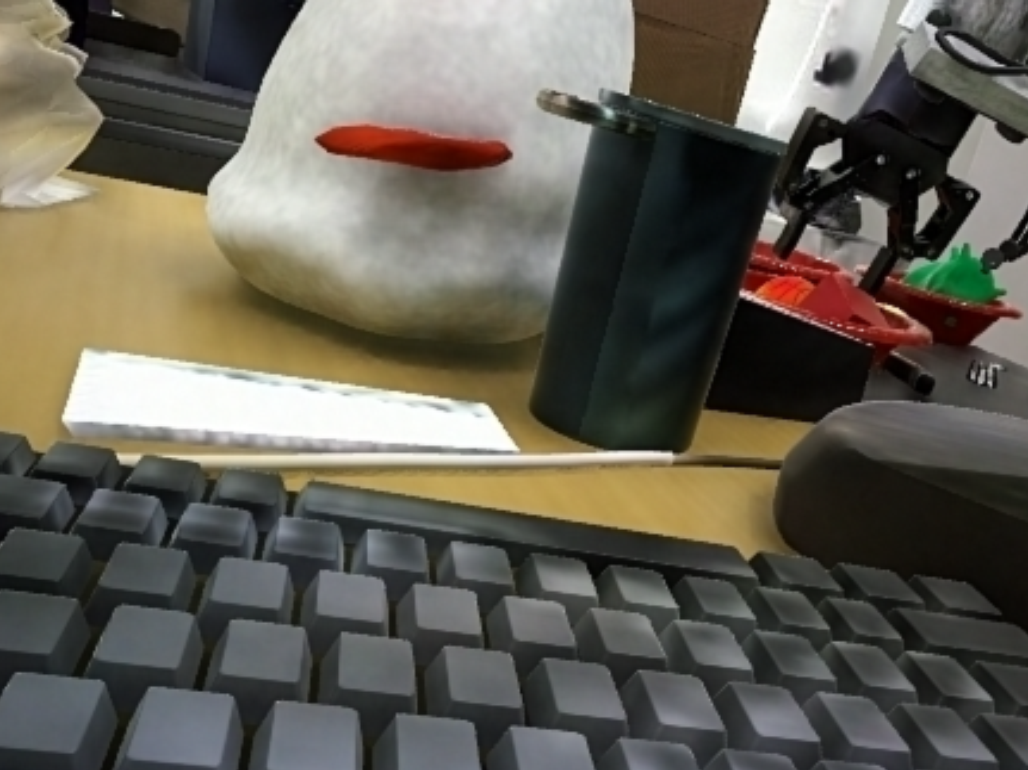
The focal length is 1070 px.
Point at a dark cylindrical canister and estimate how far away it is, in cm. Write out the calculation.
Pixel: (649, 373)
Endpoints: (567, 437), (666, 107)
Size in the image = √((666 − 567)² + (437 − 107)²) = 345 px
Real size ≈ 12.4 cm
Depth = focal length × real size ÷ size in the image = 1070 × 12.4 ÷ 345 = 38.5 cm
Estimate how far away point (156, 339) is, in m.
0.40
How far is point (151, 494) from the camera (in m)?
0.23
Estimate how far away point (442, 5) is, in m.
0.42
